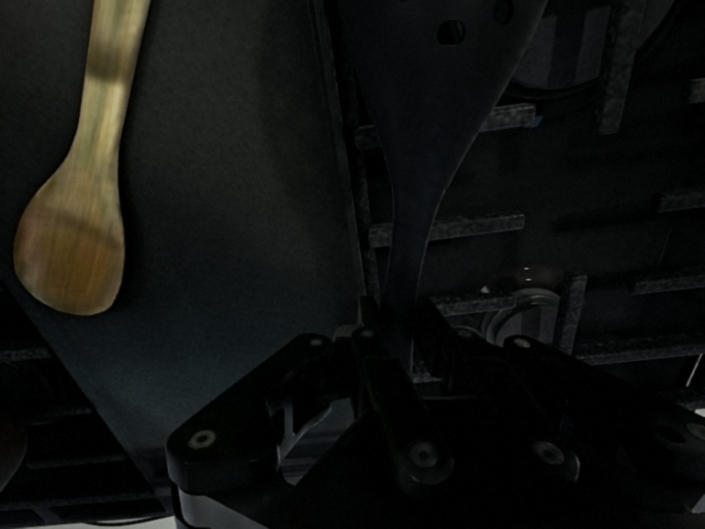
Question: I need to know: is the spot at pixel x=538, y=228 over 400 millimeters from the camera? Return a boolean.
Answer: false

Question: Quick one: the black utensil @ x=453, y=93 nearer the lens than the wooden spoon @ x=66, y=243? Return a boolean.
Answer: true

Question: Which is farther away in this picture, the spot at pixel x=114, y=472 or the spot at pixel x=115, y=61?
Answer: spot at pixel x=114, y=472

Question: What's the distance from my viewpoint to the spot at pixel x=319, y=445 (millimetres)?
Answer: 316

Question: Please report the distance between the lens and the spot at pixel x=386, y=487. Use millimetres.
Answer: 67

